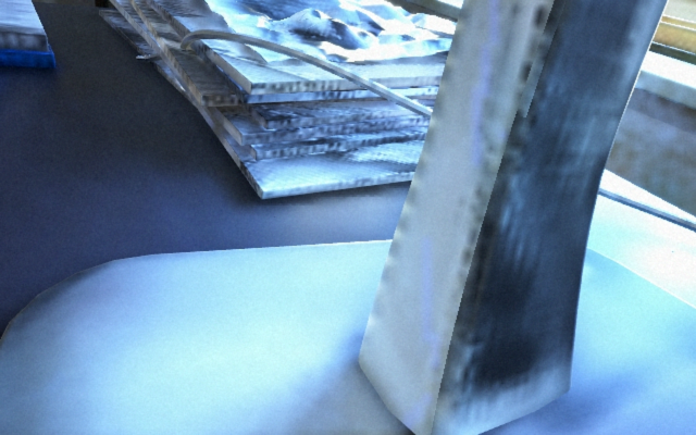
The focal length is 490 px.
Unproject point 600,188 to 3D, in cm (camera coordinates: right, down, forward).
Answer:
(10.9, -1.2, 21.0)

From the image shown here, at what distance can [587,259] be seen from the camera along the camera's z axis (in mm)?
161

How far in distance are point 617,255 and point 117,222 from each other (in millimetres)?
183

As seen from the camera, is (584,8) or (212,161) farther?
(212,161)

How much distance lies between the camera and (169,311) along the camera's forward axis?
0.372 feet

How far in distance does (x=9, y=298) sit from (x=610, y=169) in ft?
1.439

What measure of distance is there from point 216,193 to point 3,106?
0.370 feet

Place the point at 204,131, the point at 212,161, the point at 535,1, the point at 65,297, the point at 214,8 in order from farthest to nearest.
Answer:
the point at 214,8 → the point at 204,131 → the point at 212,161 → the point at 65,297 → the point at 535,1

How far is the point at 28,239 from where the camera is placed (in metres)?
0.140

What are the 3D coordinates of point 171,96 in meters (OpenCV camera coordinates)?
(-0.093, -0.064, 0.256)

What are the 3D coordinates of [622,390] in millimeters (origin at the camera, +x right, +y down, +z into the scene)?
(64, 40, 113)

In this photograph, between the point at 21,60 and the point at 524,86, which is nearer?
the point at 524,86

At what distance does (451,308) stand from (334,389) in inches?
1.26

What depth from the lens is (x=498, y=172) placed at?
81 mm

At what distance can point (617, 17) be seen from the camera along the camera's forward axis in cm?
7.8

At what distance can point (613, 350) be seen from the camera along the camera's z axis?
124 millimetres

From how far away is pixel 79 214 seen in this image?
154 millimetres

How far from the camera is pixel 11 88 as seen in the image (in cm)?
22.9

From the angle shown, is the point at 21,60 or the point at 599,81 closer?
the point at 599,81

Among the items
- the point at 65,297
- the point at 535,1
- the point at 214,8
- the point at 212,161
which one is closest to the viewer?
the point at 535,1

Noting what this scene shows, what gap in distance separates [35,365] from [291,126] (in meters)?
0.131

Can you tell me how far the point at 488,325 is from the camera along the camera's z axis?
3.55 inches
